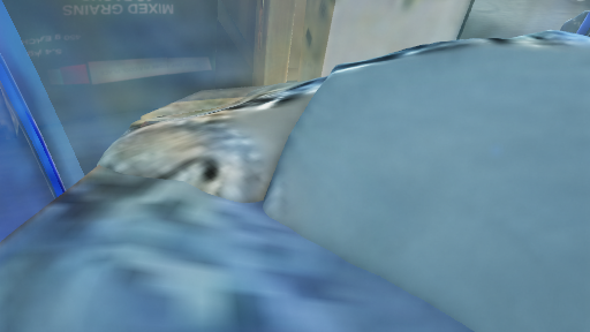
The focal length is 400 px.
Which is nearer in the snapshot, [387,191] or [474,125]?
[387,191]

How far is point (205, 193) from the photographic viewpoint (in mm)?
117

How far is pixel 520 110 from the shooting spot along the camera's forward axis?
0.134 m

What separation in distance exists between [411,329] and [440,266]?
0.058 ft

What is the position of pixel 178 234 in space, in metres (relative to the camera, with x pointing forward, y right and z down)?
(0.092, -0.027, 0.016)

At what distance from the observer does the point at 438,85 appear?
0.155 metres

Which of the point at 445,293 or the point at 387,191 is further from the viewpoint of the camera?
the point at 387,191

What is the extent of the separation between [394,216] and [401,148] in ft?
0.087

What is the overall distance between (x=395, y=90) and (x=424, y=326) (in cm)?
9.7

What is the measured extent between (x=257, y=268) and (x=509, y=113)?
3.94 inches

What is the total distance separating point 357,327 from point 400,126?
7.2cm

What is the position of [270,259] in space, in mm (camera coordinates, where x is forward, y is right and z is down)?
(87, -5, 20)

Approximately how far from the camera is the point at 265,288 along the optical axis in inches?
3.04

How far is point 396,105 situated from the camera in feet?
0.456

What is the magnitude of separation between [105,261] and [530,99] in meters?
0.142

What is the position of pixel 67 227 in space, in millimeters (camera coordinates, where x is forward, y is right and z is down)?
(96, -55, 15)

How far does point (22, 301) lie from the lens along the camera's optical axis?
0.226ft

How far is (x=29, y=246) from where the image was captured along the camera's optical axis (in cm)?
8.9

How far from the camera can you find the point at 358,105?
5.55 inches

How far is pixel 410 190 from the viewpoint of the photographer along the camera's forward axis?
0.337ft

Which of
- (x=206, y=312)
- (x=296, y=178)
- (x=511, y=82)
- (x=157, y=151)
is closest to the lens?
(x=206, y=312)

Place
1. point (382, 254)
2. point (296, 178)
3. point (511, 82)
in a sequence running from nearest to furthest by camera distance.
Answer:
point (382, 254) → point (296, 178) → point (511, 82)

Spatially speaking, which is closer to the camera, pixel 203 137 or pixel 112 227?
pixel 112 227
